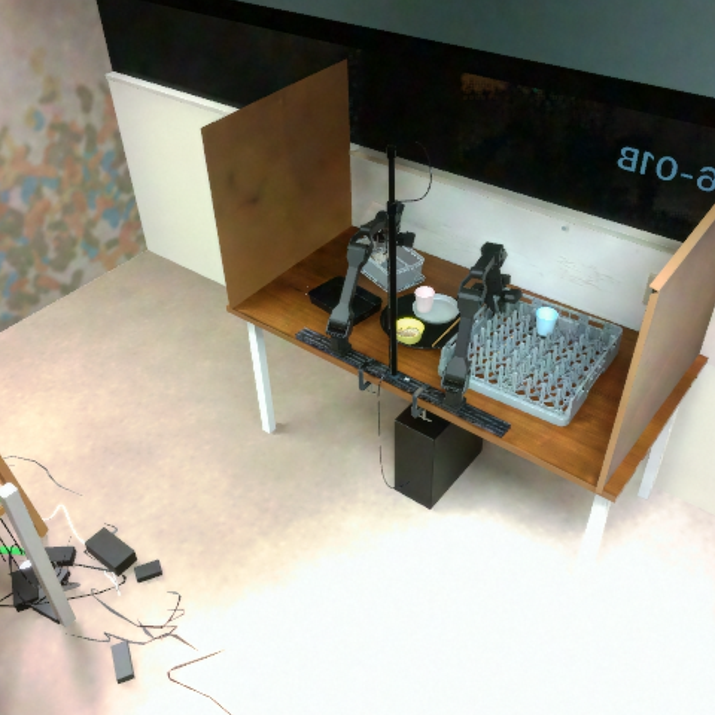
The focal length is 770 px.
Seen from the camera, the grey plate at (441, 306) lies at a depth of 10.1 feet.
Measured from the camera, pixel (437, 568) is 9.9 feet away.
Along the camera's viewing axis, the grey dishwasher rack at (590, 335) is 9.5 feet out.
